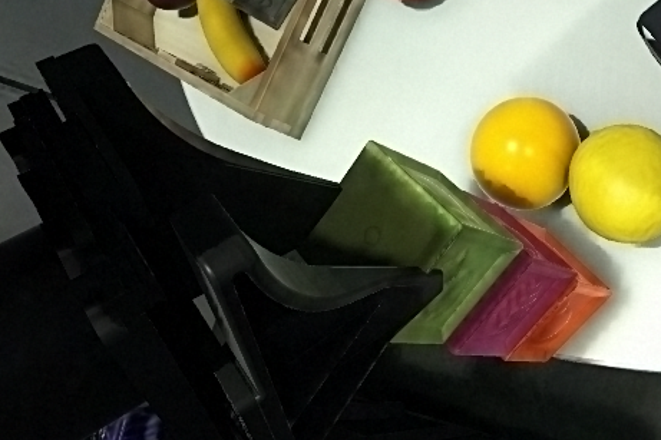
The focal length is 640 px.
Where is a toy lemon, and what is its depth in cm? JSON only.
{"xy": [637, 197], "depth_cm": 29.2}
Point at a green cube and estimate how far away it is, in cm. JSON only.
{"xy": [413, 205], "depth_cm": 22.6}
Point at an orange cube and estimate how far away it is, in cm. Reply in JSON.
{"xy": [579, 294], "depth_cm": 32.1}
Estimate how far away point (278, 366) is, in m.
0.188
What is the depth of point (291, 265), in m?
0.165
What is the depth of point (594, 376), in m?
1.046
